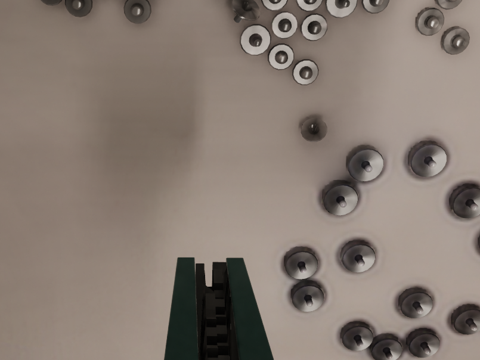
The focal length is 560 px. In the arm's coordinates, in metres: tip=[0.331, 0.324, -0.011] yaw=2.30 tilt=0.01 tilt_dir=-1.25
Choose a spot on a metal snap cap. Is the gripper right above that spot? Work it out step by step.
Metal snap cap: at (351, 258)
Where the gripper would land: (202, 188)
Gap right in the image ≈ 0.055 m
Gap up in the image ≈ -0.026 m
Image right, in the arm's axes = (cos(yaw), sin(yaw)) = (cos(2.30), sin(2.30)) = (-0.666, 0.746)
Image up, in the arm's axes = (-sin(yaw), cos(yaw)) = (-0.746, -0.666)
Move = gap right × image right + gap up × image up = 0.055 × (-0.666, 0.746) + (-0.026) × (-0.746, -0.666) = (-0.017, 0.058) m
New position = tip + move = (0.331, 0.324) + (-0.017, 0.058) = (0.314, 0.382) m
Length of the move = √((-0.017)² + 0.058²) = 0.060 m
Lined up (within 0.02 m)? 0.060 ≥ 0.02, so no
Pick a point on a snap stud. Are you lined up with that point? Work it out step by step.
Snap stud: at (426, 19)
Where the gripper would land: (202, 188)
Gap right in the image ≈ 0.068 m
Gap up in the image ≈ 0.059 m
Image right, in the arm's axes = (cos(yaw), sin(yaw)) = (cos(2.30), sin(2.30)) = (-0.666, 0.746)
Image up, in the arm's axes = (-sin(yaw), cos(yaw)) = (-0.746, -0.666)
Move = gap right × image right + gap up × image up = 0.068 × (-0.666, 0.746) + 0.059 × (-0.746, -0.666) = (-0.089, 0.011) m
New position = tip + move = (0.331, 0.324) + (-0.089, 0.011) = (0.242, 0.335) m
Length of the move = √((-0.089)² + 0.011²) = 0.090 m
Lined up (within 0.02 m)? 0.090 ≥ 0.02, so no
